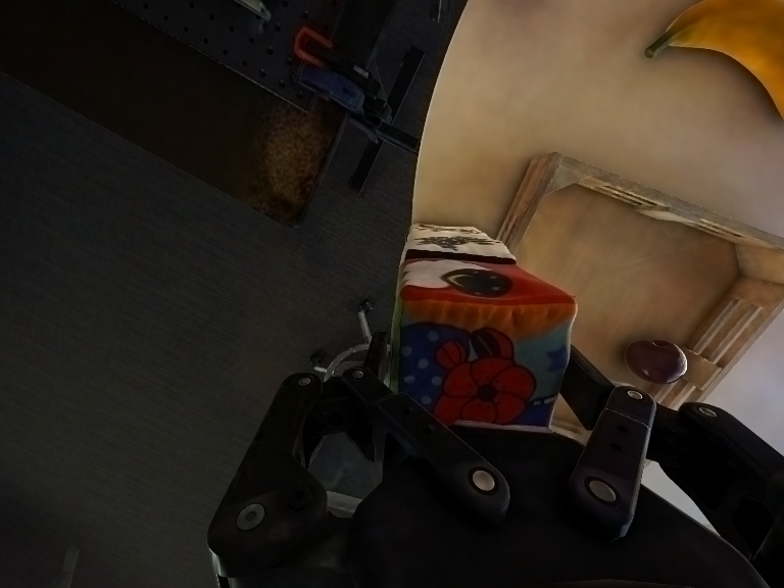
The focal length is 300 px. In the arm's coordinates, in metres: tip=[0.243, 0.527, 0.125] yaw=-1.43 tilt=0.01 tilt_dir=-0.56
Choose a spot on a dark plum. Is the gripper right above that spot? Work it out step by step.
Dark plum: at (669, 364)
Spot straight below the gripper: (454, 311)
Gap right in the image ≈ 0.258 m
Gap up in the image ≈ -0.090 m
Image right, in the arm's axes = (cos(yaw), sin(yaw)) = (cos(-1.43), sin(-1.43)) = (0.140, -0.990)
Image up, in the arm's axes = (-sin(yaw), cos(yaw)) = (0.990, 0.140)
Move = gap right * image right + gap up * image up = 0.258 * (0.140, -0.990) + (-0.090) * (0.990, 0.140) = (-0.053, -0.268) m
New position = tip + move = (0.243, 0.527) + (-0.053, -0.268) = (0.190, 0.259) m
Length of the move = sqrt((-0.053)^2 + (-0.268)^2) = 0.273 m
Lined up (within 0.02 m)? 0.273 >= 0.02, so no
